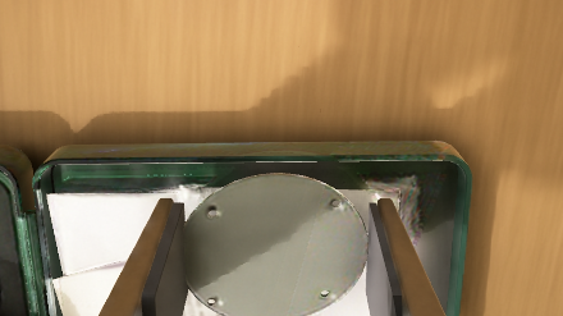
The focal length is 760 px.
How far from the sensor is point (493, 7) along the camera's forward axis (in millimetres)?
223

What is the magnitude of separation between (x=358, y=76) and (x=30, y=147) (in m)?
0.106

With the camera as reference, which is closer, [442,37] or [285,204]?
[285,204]

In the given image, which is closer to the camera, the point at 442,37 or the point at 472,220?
the point at 442,37

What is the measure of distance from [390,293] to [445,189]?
7.3 centimetres

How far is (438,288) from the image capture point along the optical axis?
245mm

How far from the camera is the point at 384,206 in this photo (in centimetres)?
20.6

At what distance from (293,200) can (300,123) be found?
0.040 metres

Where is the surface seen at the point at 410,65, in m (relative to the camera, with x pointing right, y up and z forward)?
(0.039, 0.028, 0.230)

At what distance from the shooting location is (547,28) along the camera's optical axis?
0.226m

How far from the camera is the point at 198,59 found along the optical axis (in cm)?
22.9

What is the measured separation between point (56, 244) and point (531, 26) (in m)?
0.159

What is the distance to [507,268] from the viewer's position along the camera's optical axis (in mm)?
254

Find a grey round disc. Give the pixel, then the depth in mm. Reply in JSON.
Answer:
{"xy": [270, 244], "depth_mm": 210}

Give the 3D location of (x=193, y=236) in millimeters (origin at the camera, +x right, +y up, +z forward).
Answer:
(-24, -21, 208)

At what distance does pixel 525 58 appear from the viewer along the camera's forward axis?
9.00 inches

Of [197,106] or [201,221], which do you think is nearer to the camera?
[201,221]

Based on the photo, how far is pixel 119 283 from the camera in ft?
0.549
